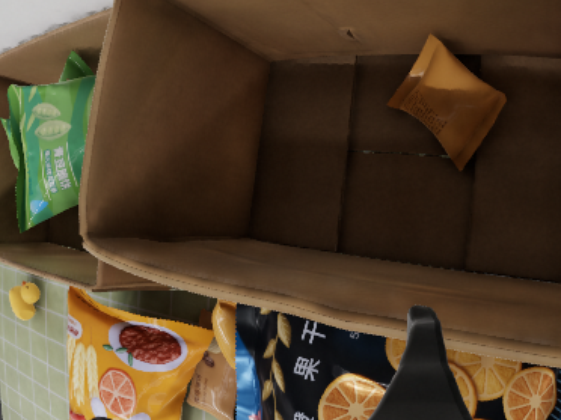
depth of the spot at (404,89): 12.4 inches
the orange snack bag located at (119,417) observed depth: 14.0 inches
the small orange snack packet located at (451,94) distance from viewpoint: 11.0 inches
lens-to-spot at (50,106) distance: 13.4 inches
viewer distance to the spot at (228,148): 14.0 inches
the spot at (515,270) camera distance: 11.1 inches
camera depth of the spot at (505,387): 8.1 inches
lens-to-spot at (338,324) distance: 6.3 inches
